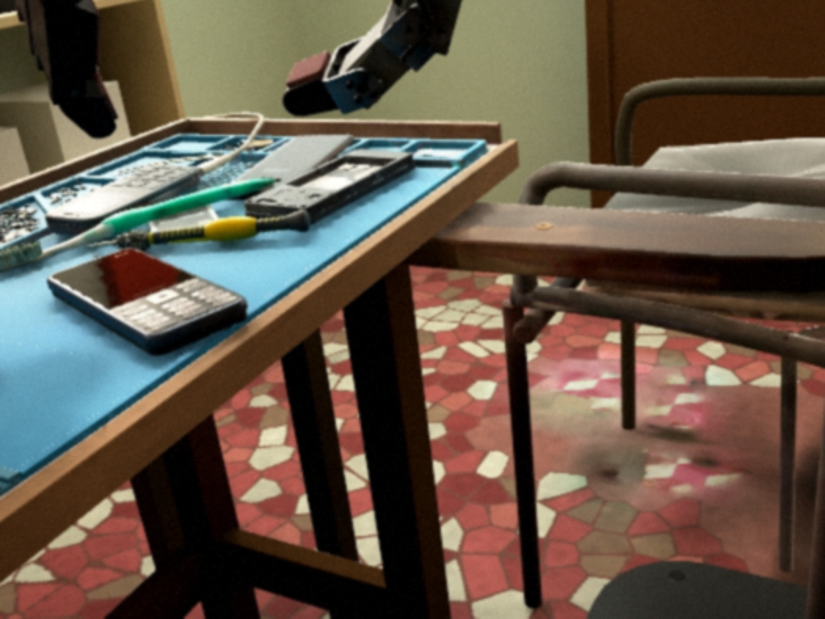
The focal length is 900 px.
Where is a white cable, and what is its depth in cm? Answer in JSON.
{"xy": [214, 162], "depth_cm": 65.6}
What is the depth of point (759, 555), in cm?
132.9
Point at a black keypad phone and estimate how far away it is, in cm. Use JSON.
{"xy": [154, 296], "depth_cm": 42.7}
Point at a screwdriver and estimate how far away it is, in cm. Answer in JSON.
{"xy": [209, 234], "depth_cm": 51.8}
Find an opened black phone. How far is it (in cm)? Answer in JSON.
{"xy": [356, 180], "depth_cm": 56.7}
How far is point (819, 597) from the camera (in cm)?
36.1
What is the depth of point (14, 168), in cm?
173.9
